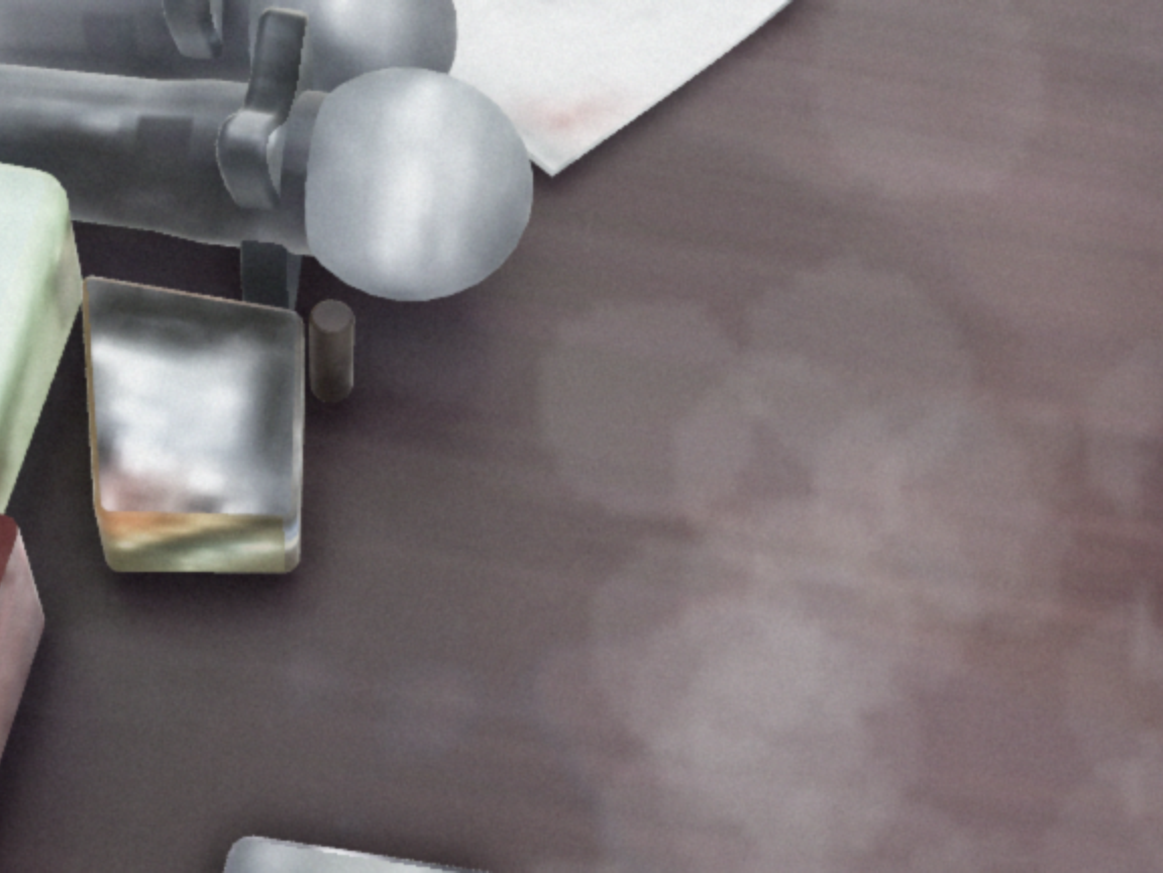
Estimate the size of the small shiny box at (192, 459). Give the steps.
Actual span ≈ 6.1 cm
Edges: (192, 293), (192, 571)
Apparent span = 571 - 293 = 278 px
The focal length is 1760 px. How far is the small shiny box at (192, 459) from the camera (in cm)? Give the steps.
Distance from the camera = focal length · actual span / apparent span = 1760 · 6.1 / 278 = 38.6 cm
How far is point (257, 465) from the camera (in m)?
0.375
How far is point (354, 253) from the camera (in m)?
0.394
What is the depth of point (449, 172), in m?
0.386
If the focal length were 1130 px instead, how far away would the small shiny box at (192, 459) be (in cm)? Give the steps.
Distance from the camera = focal length · actual span / apparent span = 1130 · 6.1 / 278 = 24.8 cm
